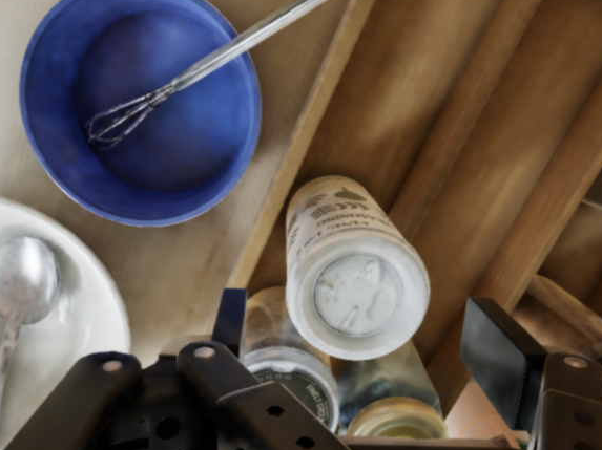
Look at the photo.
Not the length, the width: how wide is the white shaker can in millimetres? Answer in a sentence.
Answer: It's about 47 mm across.
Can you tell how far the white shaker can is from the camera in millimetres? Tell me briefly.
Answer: Roughly 171 mm from the viewpoint.
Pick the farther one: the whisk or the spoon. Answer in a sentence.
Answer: The spoon sits farther back.
